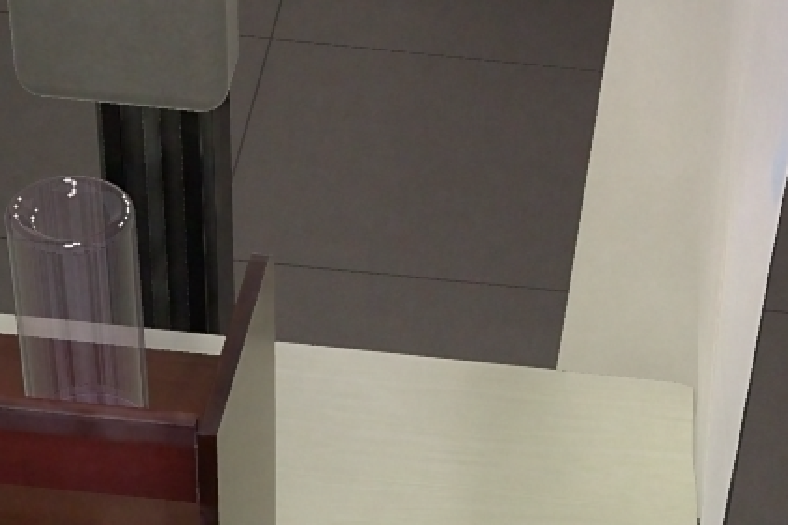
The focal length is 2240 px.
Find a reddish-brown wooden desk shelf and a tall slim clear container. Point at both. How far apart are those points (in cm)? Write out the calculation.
Reddish-brown wooden desk shelf: pixel (73, 469), depth ≈ 126.0 cm
Tall slim clear container: pixel (62, 326), depth ≈ 125.6 cm
Difference in the image plane ≈ 8.1 cm
Depth difference = 126.0 − 125.6 = 0.4 cm
Distance = √(difference in the image plane² + depth difference²) = √(8.1² + 0.4²) = 8.1 cm
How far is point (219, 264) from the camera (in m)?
2.070
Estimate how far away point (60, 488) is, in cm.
127.0
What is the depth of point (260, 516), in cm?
145.2
